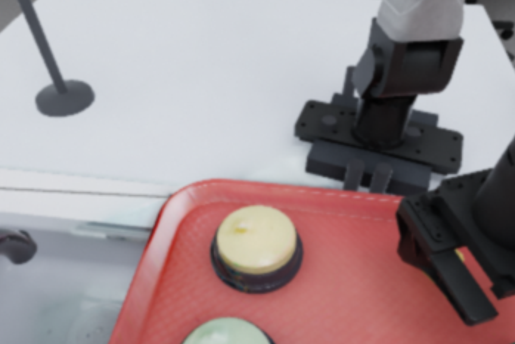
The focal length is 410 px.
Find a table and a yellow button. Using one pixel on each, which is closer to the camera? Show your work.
Table: at (28, 192), depth ≈ 45.8 cm
Yellow button: at (263, 242), depth ≈ 36.4 cm
Depths: 36.4 < 45.8
Closer: yellow button
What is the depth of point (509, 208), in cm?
24.9
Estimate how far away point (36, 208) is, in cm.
44.3
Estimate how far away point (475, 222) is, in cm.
28.0
